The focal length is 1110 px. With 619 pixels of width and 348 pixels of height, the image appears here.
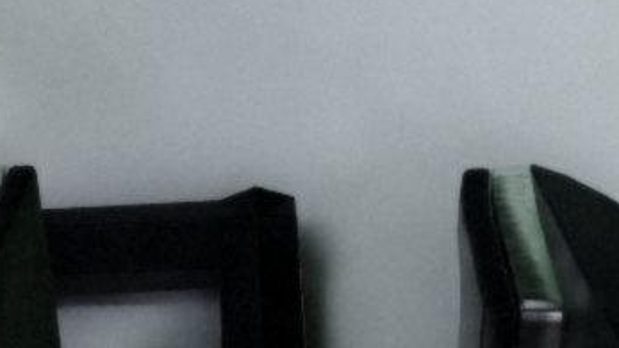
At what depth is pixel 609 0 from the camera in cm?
14.0

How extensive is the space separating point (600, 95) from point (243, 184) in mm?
44

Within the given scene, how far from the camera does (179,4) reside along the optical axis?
139 mm

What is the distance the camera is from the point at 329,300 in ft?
0.377

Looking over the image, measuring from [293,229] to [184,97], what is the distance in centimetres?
2.9

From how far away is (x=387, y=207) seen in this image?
4.79 inches

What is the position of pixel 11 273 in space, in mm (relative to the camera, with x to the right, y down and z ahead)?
(-21, 7, 77)

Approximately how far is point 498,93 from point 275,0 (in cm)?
3.1

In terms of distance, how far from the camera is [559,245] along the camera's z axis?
7.4cm

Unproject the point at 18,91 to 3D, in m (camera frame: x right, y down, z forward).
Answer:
(-0.034, -0.010, 0.130)

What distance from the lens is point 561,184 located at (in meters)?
0.082

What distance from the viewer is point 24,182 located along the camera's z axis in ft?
0.272

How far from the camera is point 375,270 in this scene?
0.117m

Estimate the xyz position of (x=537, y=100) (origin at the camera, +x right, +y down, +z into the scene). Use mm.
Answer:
(27, -9, 130)

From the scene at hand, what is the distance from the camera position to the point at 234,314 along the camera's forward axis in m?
0.105

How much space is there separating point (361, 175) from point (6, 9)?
5.1cm
